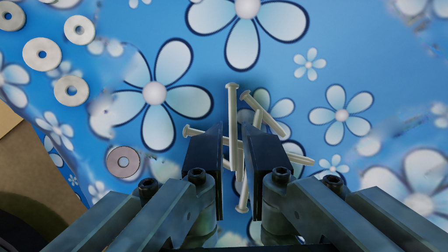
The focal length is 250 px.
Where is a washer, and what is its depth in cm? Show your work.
Position in the image: (12, 25)
Edge pixels: (12, 2), (12, 31)
Span in the image = 31 - 2 = 29 px
True span ≈ 1.5 cm
Distance = focal length · true span / span in the image = 250 · 1.5 / 29 = 12.9 cm
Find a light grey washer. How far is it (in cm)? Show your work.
Position in the image: (62, 82)
Edge pixels: (71, 75), (71, 106)
Span in the image = 106 - 75 = 31 px
True span ≈ 1.8 cm
Distance = focal length · true span / span in the image = 250 · 1.8 / 31 = 14.5 cm
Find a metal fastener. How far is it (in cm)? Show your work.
Position in the image: (232, 88)
Edge pixels: (232, 82), (232, 171)
Span in the image = 171 - 82 = 89 px
True span ≈ 5.0 cm
Distance = focal length · true span / span in the image = 250 · 5.0 / 89 = 14.0 cm
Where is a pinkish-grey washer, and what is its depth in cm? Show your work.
Position in the image: (123, 151)
Edge pixels: (111, 173), (135, 150)
Span in the image = √((135 - 111)² + (173 - 150)²) = 33 px
True span ≈ 1.9 cm
Distance = focal length · true span / span in the image = 250 · 1.9 / 33 = 14.4 cm
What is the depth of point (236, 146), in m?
0.138
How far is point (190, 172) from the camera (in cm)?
7.0
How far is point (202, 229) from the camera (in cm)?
7.3
